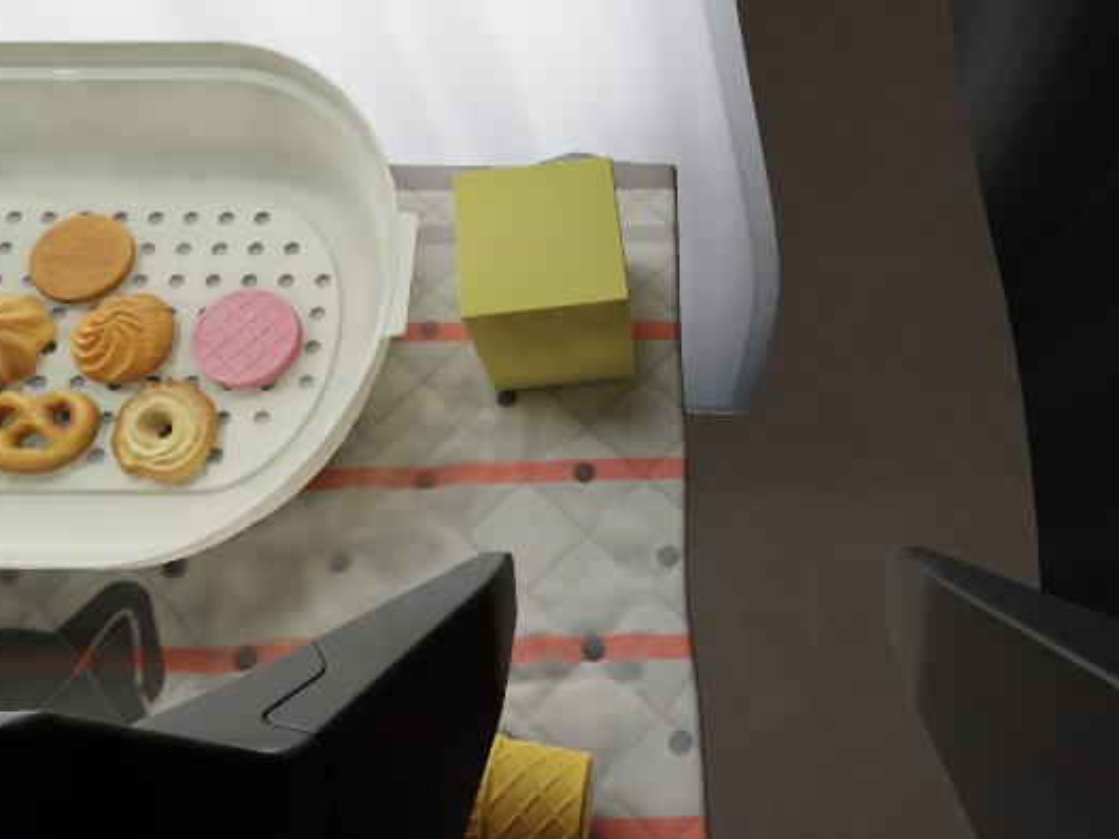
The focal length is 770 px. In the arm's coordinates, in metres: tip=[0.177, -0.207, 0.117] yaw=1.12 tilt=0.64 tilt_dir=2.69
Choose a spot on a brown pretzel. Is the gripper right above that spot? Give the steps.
Brown pretzel: at (64, 447)
Going straight down, the gripper lands at: (669, 667)
Gap right in the image ≈ -0.236 m
Gap up in the image ≈ 0.086 m
Image right, in the arm's axes = (cos(yaw), sin(yaw)) = (cos(1.12), sin(1.12)) = (0.436, 0.900)
Image up, in the arm's axes = (-sin(yaw), cos(yaw)) = (-0.900, 0.436)
Move = gap right × image right + gap up × image up = -0.236 × (0.436, 0.900) + 0.086 × (-0.900, 0.436) = (-0.180, -0.175) m
Goal = tip + move = (0.177, -0.207) + (-0.180, -0.175) = (-0.003, -0.382) m
Length of the move = √((-0.180)² + (-0.175)²) = 0.251 m
Lined up (within 0.02 m)? 0.251 ≥ 0.02, so no
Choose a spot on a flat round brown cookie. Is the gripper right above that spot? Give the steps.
Flat round brown cookie: at (85, 266)
Going straight down, the gripper lands at: (669, 667)
Gap right in the image ≈ -0.247 m
Gap up in the image ≈ 0.169 m
Image right, in the arm's axes = (cos(yaw), sin(yaw)) = (cos(1.12), sin(1.12)) = (0.436, 0.900)
Image up, in the arm's axes = (-sin(yaw), cos(yaw)) = (-0.900, 0.436)
Move = gap right × image right + gap up × image up = -0.247 × (0.436, 0.900) + 0.169 × (-0.900, 0.436) = (-0.260, -0.149) m
Goal = tip + move = (0.177, -0.207) + (-0.260, -0.149) = (-0.083, -0.356) m
Length of the move = √((-0.260)² + (-0.149)²) = 0.300 m
Lined up (within 0.02 m)? 0.300 ≥ 0.02, so no
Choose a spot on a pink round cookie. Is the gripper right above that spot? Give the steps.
Pink round cookie: at (243, 360)
Going straight down, the gripper lands at: (669, 667)
Gap right in the image ≈ -0.172 m
Gap up in the image ≈ 0.123 m
Image right, in the arm's axes = (cos(yaw), sin(yaw)) = (cos(1.12), sin(1.12)) = (0.436, 0.900)
Image up, in the arm's axes = (-sin(yaw), cos(yaw)) = (-0.900, 0.436)
Move = gap right × image right + gap up × image up = -0.172 × (0.436, 0.900) + 0.123 × (-0.900, 0.436) = (-0.186, -0.101) m
Goal = tip + move = (0.177, -0.207) + (-0.186, -0.101) = (-0.009, -0.308) m
Length of the move = √((-0.186)² + (-0.101)²) = 0.212 m
Lined up (within 0.02 m)? 0.212 ≥ 0.02, so no
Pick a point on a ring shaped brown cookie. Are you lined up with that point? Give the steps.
Ring shaped brown cookie: at (149, 436)
Going straight down, the gripper lands at: (669, 667)
Gap right in the image ≈ -0.205 m
Gap up in the image ≈ 0.091 m
Image right, in the arm's axes = (cos(yaw), sin(yaw)) = (cos(1.12), sin(1.12)) = (0.436, 0.900)
Image up, in the arm's axes = (-sin(yaw), cos(yaw)) = (-0.900, 0.436)
Move = gap right × image right + gap up × image up = -0.205 × (0.436, 0.900) + 0.091 × (-0.900, 0.436) = (-0.171, -0.145) m
Goal = tip + move = (0.177, -0.207) + (-0.171, -0.145) = (0.006, -0.352) m
Length of the move = √((-0.171)² + (-0.145)²) = 0.224 m
Lined up (within 0.02 m)? 0.224 ≥ 0.02, so no
